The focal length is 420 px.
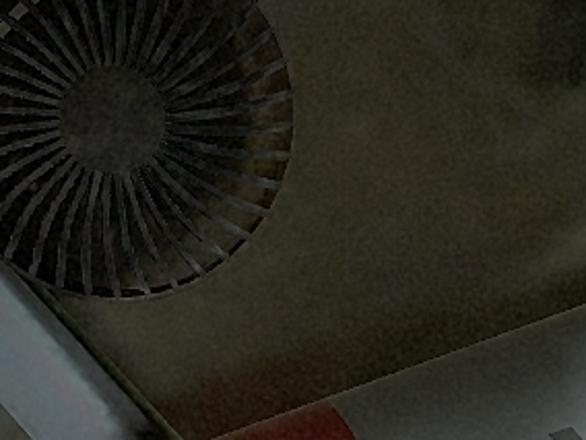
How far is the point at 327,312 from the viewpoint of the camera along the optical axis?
1.027 ft

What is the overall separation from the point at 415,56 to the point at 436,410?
9.29 inches

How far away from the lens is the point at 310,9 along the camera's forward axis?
322 millimetres

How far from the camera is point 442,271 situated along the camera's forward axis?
33.0 centimetres

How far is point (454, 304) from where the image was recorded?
1.084ft

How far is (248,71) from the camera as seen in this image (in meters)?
0.256

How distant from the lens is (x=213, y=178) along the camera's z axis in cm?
24.9

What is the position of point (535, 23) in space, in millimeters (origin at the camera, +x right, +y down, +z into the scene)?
(150, -130, 350)

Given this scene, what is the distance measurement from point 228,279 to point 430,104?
0.618ft

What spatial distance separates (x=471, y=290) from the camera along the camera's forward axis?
33.3 cm

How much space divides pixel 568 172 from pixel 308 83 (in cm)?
18.7

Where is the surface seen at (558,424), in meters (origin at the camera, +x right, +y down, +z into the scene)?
(0.102, 0.088, 0.204)

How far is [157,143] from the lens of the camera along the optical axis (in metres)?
0.216

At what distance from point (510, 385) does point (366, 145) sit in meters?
0.173
